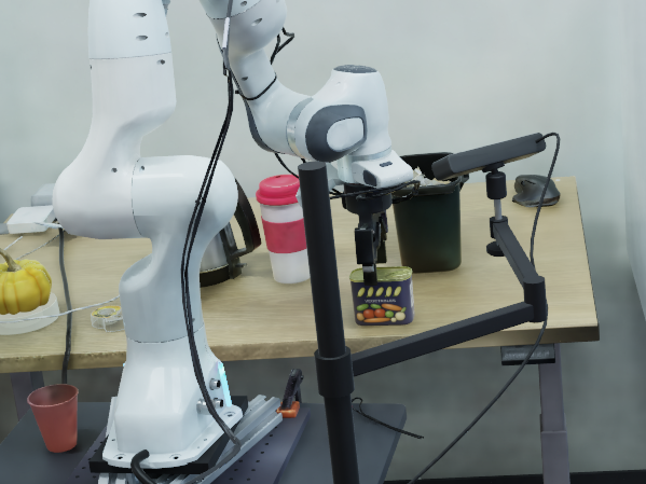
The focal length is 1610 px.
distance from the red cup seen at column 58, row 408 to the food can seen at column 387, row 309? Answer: Roughly 0.6m in a straight line.
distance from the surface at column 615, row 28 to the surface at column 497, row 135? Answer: Roughly 0.3m in a straight line.
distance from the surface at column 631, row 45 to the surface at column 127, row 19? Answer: Roughly 1.1m in a straight line.
